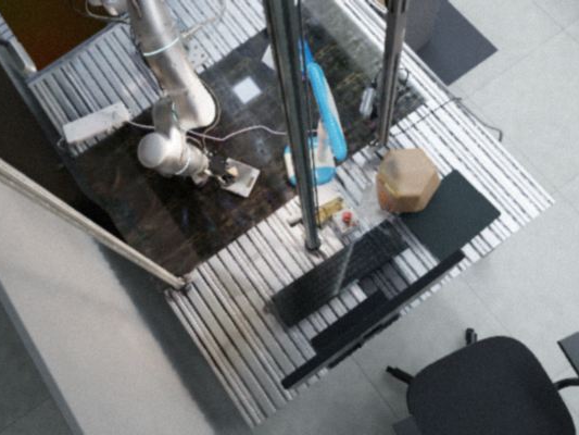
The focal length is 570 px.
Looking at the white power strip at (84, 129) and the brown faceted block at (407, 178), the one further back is the white power strip.
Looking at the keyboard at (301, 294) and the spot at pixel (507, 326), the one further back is the spot at pixel (507, 326).
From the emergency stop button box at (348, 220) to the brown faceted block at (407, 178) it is 0.22 m.
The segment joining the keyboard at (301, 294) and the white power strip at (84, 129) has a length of 0.98 m.
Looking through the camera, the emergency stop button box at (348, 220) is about 1.78 m away.
